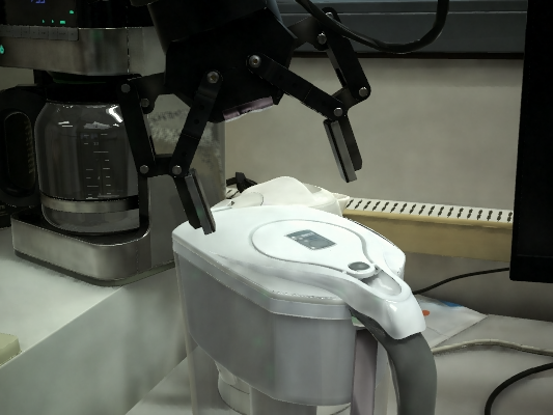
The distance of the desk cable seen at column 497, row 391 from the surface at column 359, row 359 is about 39 cm.
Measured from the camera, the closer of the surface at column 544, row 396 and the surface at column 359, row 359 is the surface at column 359, row 359.
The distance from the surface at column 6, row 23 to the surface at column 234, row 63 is 49 cm.
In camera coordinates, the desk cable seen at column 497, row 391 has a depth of 86 cm.
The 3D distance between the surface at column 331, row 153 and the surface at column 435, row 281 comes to 24 cm.
